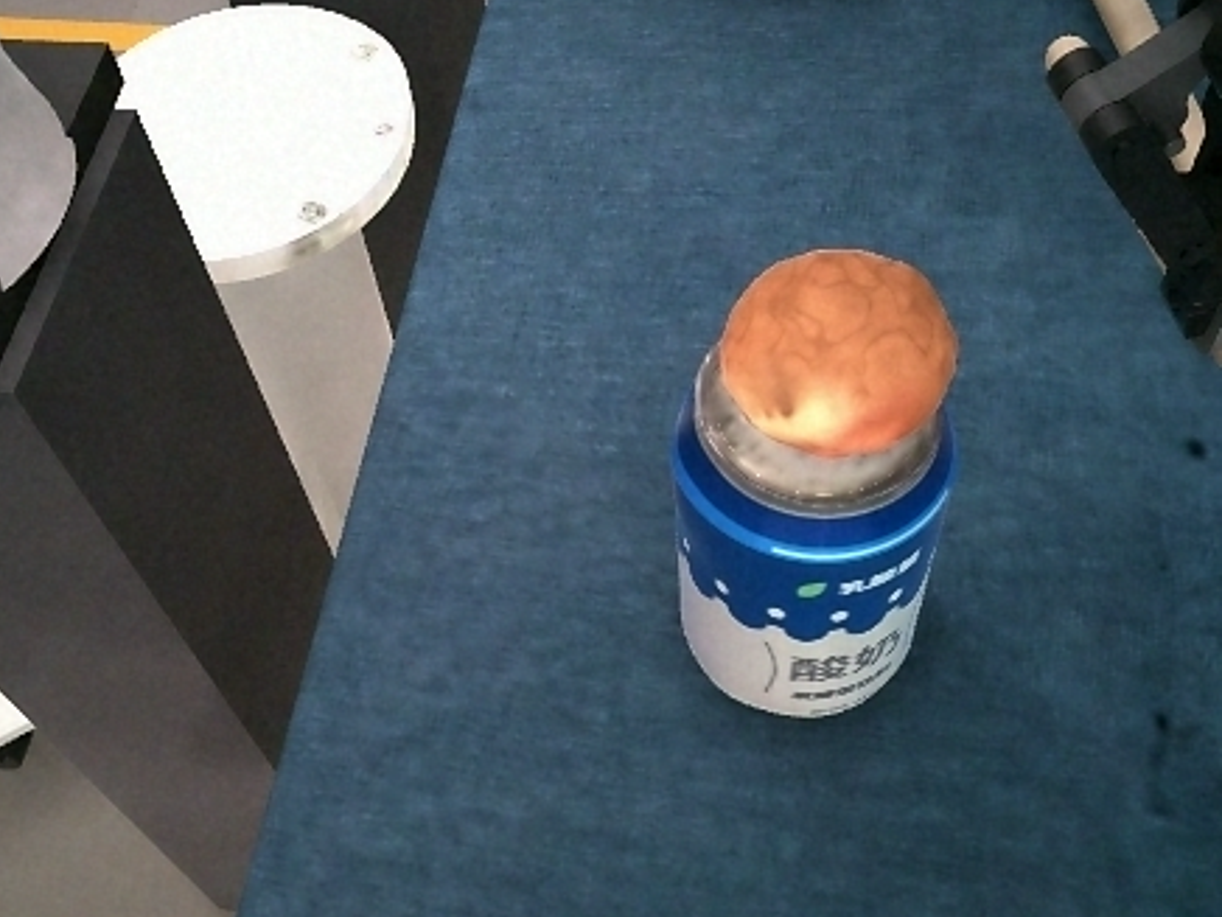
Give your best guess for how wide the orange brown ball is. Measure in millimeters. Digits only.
47
